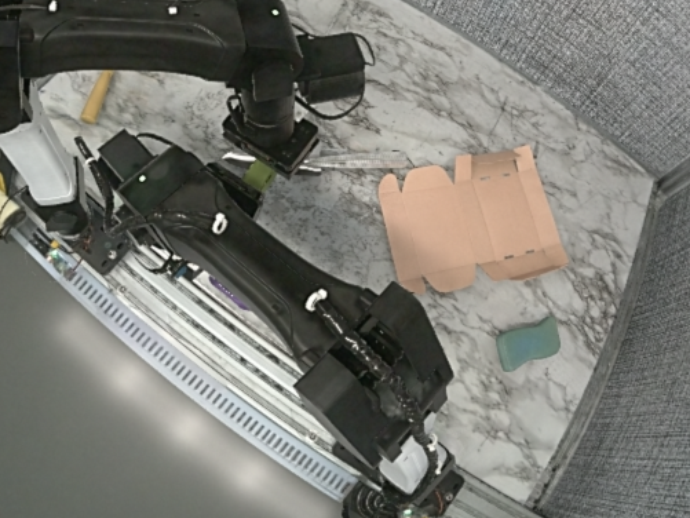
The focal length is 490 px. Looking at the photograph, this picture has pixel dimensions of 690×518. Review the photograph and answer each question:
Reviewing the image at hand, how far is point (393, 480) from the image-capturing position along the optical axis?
20.31 inches

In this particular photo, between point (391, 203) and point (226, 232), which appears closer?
point (226, 232)

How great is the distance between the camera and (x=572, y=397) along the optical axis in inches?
30.40

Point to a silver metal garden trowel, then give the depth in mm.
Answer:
(393, 159), 786 mm

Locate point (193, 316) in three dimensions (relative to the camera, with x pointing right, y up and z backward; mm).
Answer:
(-215, -87, -687)

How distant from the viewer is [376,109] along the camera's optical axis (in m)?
0.837

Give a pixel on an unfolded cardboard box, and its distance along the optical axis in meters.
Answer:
[456,239], 0.794 meters

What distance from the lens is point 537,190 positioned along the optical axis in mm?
845

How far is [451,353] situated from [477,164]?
0.328 meters

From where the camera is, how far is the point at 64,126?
0.714m

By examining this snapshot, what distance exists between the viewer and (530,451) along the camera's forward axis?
736mm

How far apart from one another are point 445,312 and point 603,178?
453 mm

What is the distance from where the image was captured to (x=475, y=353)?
759 mm

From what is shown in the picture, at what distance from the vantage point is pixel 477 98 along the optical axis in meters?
0.887

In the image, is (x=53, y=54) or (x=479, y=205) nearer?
(x=53, y=54)

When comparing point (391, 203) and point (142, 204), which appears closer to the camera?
point (142, 204)

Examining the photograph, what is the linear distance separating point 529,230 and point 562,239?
0.075 meters

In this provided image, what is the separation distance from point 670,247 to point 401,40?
69.9cm

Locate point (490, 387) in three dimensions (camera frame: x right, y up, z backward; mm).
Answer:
(235, -209, -750)
